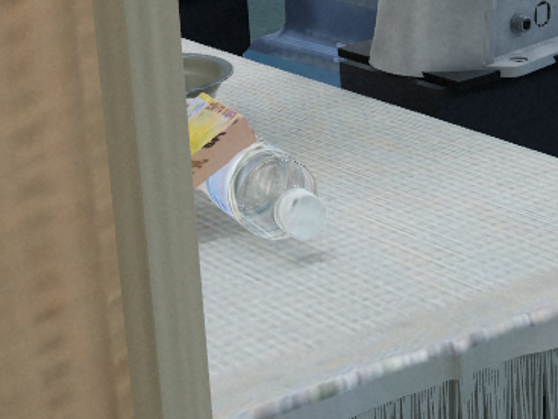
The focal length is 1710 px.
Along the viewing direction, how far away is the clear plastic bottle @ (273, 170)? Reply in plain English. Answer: Maybe 1115 mm.
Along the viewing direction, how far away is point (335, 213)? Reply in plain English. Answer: Maybe 1185 mm.
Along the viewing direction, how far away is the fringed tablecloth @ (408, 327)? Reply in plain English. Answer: Maybe 998 mm.
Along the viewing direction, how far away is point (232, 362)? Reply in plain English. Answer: Maybe 968 mm.
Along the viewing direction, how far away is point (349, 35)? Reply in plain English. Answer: Maybe 1762 mm.
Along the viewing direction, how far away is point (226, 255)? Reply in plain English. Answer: Maybe 1123 mm.
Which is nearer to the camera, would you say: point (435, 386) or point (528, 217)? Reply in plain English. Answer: Point (435, 386) is in front.
